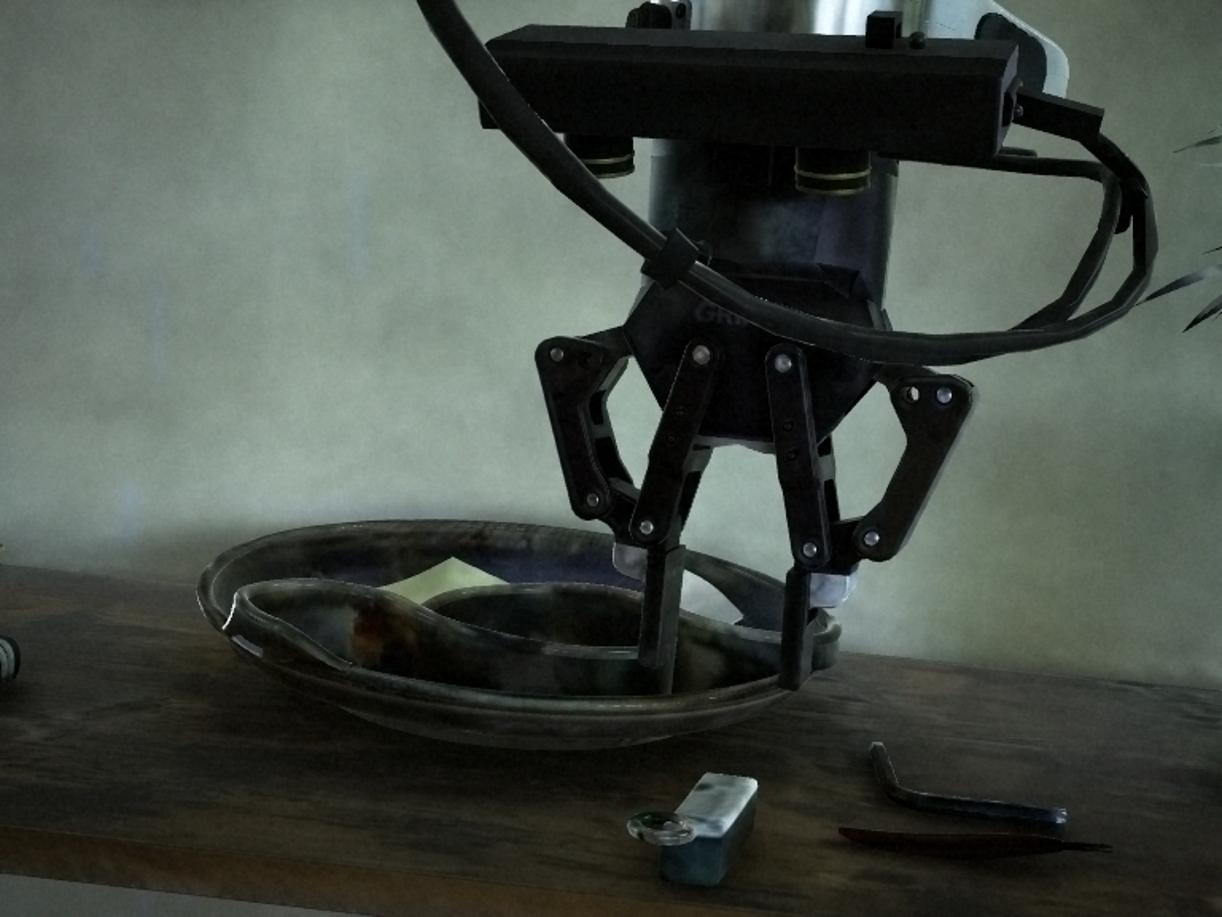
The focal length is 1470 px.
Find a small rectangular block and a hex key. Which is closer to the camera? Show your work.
Small rectangular block: at (684, 849), depth ≈ 44.8 cm
Hex key: at (914, 803), depth ≈ 53.6 cm
Comparison: 44.8 < 53.6
Answer: small rectangular block
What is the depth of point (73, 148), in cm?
79.8
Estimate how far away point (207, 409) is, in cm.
80.9
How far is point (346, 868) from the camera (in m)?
0.44
